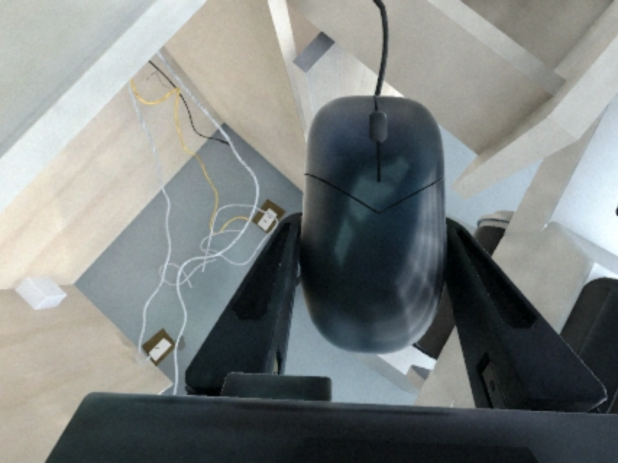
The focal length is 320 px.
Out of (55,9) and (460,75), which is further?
(460,75)

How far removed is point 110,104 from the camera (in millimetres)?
809

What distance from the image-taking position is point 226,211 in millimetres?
1176

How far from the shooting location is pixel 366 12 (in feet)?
0.741

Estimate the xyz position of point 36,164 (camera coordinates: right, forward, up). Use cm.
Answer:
(-12.4, 15.7, 3.1)

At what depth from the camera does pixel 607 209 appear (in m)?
0.295

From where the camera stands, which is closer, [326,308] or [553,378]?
[553,378]

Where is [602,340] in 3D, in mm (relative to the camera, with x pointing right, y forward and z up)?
(221, 225, -82)

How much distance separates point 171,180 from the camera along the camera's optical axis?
3.967ft

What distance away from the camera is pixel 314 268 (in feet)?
0.341

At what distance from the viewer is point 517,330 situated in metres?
0.073

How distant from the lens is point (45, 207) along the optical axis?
2.882 feet

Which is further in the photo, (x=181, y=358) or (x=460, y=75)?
(x=181, y=358)

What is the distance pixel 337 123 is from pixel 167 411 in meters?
0.095

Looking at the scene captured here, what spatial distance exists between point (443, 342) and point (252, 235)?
0.883 m

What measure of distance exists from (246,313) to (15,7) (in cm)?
17.5

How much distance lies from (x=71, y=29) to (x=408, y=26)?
185 millimetres
